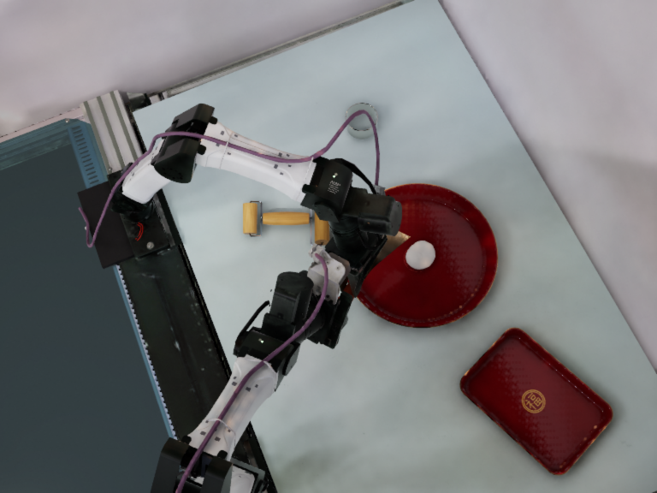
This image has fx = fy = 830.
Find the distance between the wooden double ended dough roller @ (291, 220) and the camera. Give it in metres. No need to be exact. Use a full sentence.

Looking through the camera, the wooden double ended dough roller @ (291, 220) is about 1.7 m away.

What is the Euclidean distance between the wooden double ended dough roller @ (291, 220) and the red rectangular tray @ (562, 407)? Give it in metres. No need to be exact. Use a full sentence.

The Euclidean distance from the wooden double ended dough roller @ (291, 220) to the red rectangular tray @ (562, 407) measures 0.6 m.

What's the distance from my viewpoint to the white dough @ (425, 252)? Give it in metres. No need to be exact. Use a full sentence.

Measured from the camera, the white dough @ (425, 252) is 1.6 m away.

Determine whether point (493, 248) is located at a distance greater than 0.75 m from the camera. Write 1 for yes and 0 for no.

1

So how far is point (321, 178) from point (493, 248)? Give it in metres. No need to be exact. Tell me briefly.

Straight-line distance, point (321, 178) to point (493, 248): 0.5 m.

